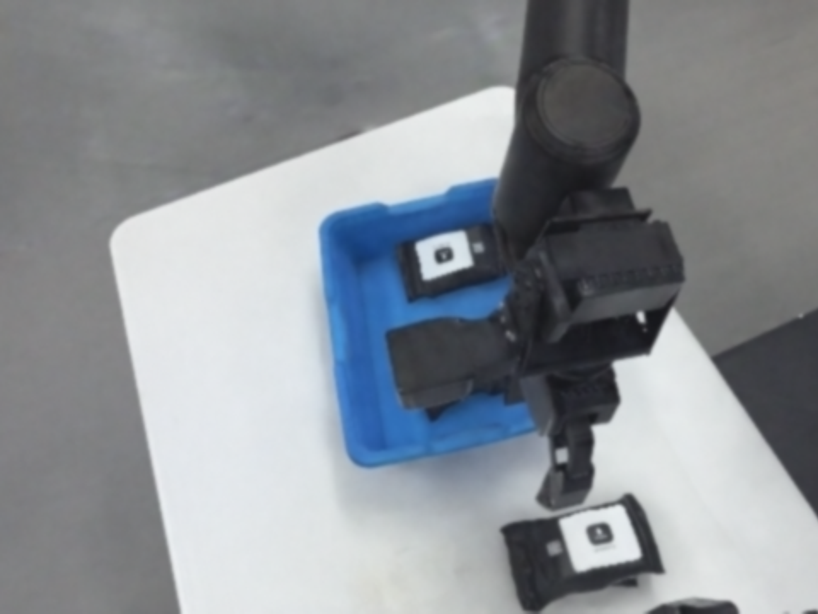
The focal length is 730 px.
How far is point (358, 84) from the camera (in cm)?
219.3
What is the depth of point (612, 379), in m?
0.500
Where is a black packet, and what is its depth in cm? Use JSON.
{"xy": [593, 548], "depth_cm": 66.1}
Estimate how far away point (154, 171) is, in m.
2.065
